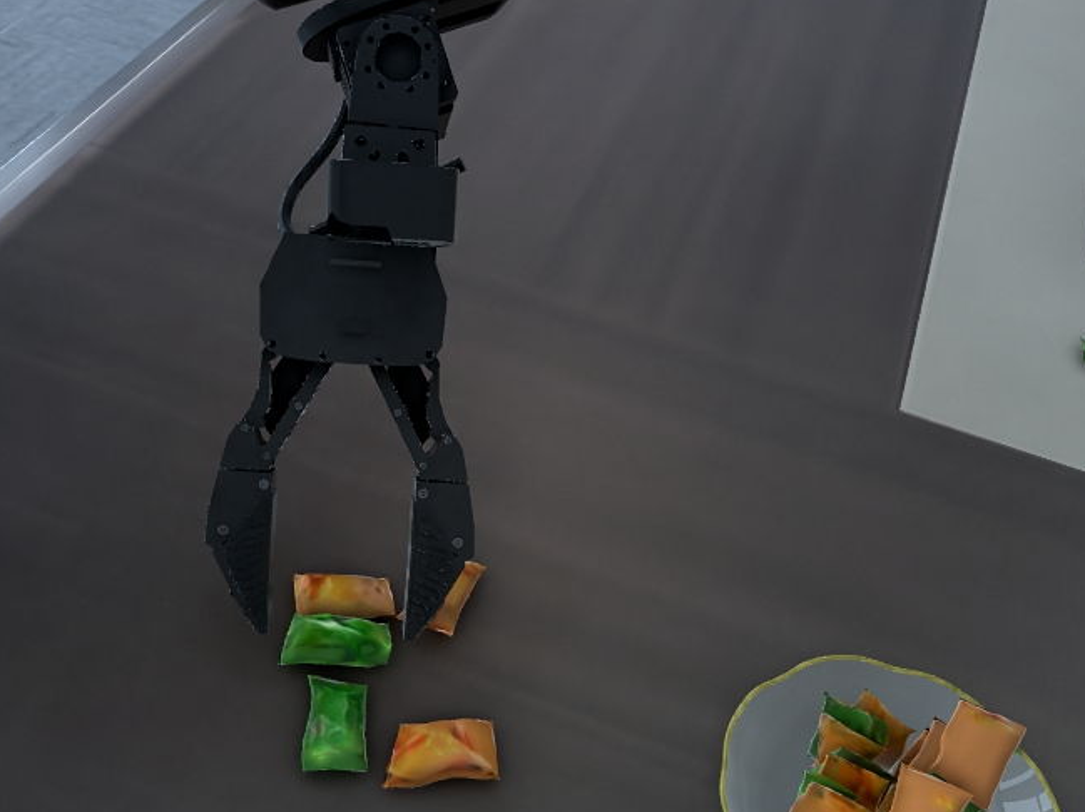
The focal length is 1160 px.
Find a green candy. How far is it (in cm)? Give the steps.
Location: (325, 637)
Edge pixels: (286, 639), (390, 641)
Size in pixels = sqrt((390 - 286)^2 + (641 - 639)^2) = 104 px
True size: about 5.1 cm
Depth = focal length * true size / size in pixels = 1160 * 5.1 / 104 = 56.9 cm
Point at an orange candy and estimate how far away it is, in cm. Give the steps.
Location: (325, 597)
Edge pixels: (294, 594), (392, 597)
Size in pixels = sqrt((392 - 294)^2 + (597 - 594)^2) = 98 px
True size: about 5.0 cm
Depth = focal length * true size / size in pixels = 1160 * 5.0 / 98 = 59.2 cm
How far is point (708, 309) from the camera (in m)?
0.769
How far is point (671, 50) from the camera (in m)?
0.982
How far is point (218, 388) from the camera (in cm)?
68.2
